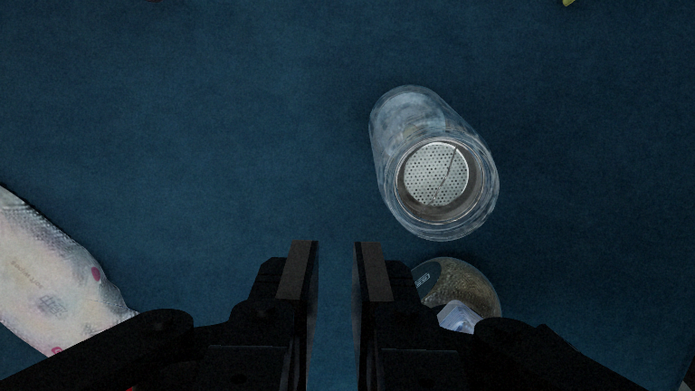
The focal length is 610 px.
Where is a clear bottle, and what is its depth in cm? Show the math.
Pixel: (397, 135)
Endpoints: (386, 205), (467, 124)
Size in pixels = sqrt((467 - 386)^2 + (205 - 124)^2) = 115 px
Physical size ≈ 6.4 cm
Depth = focal length * physical size / size in pixels = 610 * 6.4 / 115 = 33.9 cm
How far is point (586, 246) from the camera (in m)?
0.536
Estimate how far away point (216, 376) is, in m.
0.088
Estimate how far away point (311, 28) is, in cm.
48.1
